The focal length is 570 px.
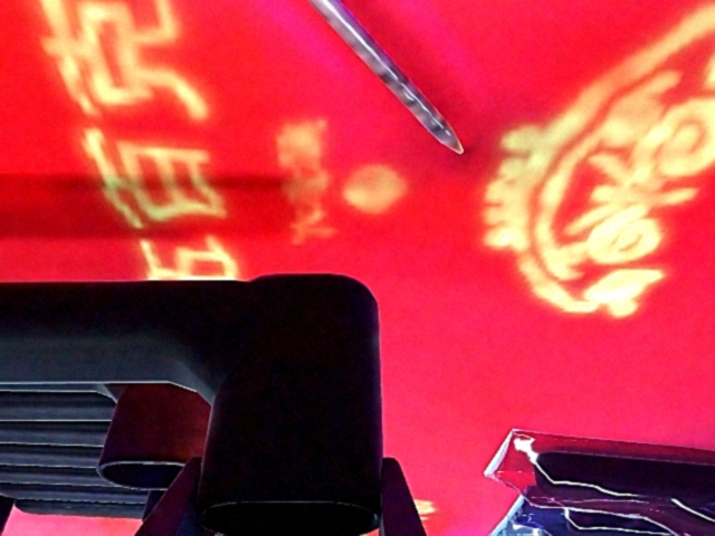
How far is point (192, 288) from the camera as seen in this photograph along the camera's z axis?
119 millimetres

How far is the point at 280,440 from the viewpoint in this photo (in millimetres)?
97

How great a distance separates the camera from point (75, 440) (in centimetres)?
22.5

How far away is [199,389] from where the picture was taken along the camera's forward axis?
11.8 centimetres

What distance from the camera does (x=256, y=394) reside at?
0.103 meters

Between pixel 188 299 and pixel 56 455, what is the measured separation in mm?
166

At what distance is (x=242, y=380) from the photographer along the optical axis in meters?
0.105

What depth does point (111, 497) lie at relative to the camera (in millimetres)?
276

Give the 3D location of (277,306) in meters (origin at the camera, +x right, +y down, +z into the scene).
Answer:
(-0.016, 0.008, 0.115)

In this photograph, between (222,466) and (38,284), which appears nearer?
(222,466)

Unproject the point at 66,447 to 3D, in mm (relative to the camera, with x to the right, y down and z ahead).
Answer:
(-120, 74, 236)

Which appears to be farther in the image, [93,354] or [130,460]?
[130,460]

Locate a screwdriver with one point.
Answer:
(330, 10)

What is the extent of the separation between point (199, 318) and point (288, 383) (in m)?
0.024

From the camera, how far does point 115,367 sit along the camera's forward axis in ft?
0.394

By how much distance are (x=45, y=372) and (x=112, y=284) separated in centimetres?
2.4

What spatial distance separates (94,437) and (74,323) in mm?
129

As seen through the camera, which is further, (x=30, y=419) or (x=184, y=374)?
(x=30, y=419)
